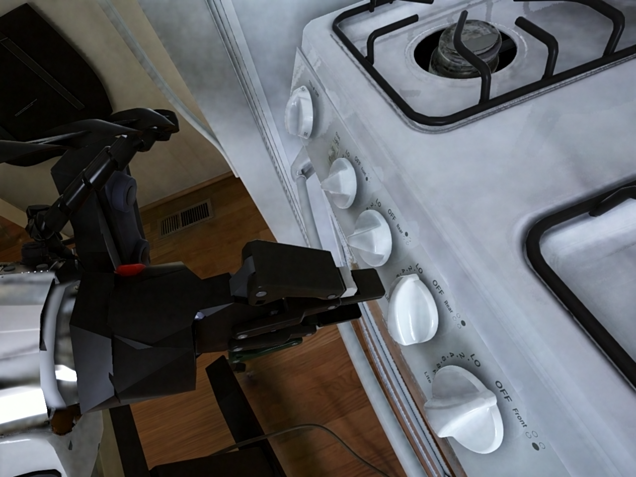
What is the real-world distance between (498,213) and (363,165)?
0.12 metres

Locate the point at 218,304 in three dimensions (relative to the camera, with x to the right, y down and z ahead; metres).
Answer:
(-0.051, 0.034, 0.158)

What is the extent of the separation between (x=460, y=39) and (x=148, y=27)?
3.848 feet

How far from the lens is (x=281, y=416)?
1.00 m

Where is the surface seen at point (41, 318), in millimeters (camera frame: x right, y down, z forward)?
(-115, 33, 127)

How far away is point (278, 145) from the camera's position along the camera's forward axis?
2.085ft

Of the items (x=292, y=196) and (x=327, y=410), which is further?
(x=327, y=410)

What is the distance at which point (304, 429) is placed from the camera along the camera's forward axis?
3.173 ft

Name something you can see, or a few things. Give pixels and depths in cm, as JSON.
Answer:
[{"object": "knob", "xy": [300, 115], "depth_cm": 36.5}, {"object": "black stove grate", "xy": [602, 7], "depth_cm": 24.4}]

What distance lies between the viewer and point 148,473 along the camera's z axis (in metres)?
0.42

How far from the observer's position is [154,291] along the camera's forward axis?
154 mm

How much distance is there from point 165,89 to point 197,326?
45.0 cm

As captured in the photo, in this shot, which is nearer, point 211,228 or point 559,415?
point 559,415

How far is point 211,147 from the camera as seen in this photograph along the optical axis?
1.47 metres

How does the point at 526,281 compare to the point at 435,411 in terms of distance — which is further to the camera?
the point at 435,411

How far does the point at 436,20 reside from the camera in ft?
1.22

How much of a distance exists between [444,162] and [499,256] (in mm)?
82

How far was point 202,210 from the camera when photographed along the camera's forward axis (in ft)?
5.01
